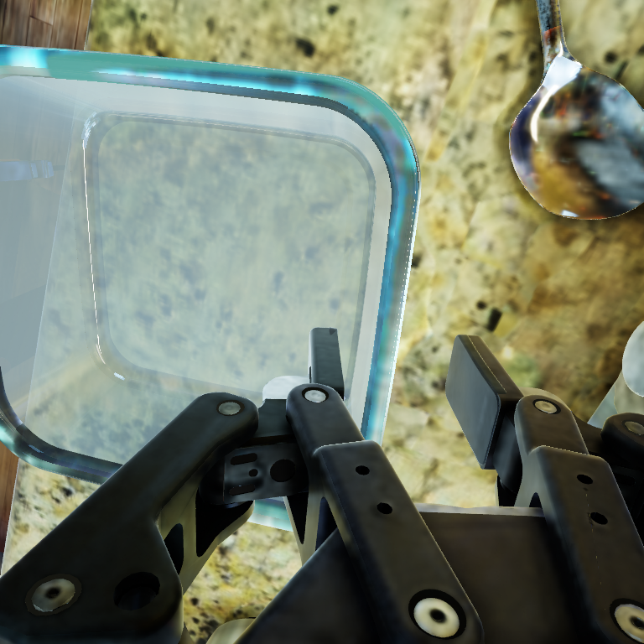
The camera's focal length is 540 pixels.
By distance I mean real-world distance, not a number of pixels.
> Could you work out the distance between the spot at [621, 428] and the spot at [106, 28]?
roughly 9 inches
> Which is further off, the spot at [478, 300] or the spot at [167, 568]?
the spot at [478, 300]
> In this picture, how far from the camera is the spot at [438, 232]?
roughly 8 inches
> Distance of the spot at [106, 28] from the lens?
roughly 8 inches
